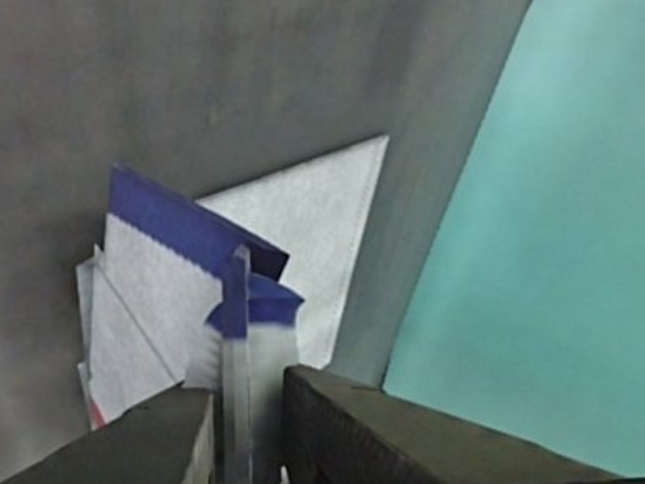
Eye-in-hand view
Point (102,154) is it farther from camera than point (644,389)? no
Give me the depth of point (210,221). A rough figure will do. around 10 cm
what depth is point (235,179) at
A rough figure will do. around 25 cm
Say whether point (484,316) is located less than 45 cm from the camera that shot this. no
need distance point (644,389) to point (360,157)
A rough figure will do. around 46 cm
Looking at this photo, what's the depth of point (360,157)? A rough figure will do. around 35 cm
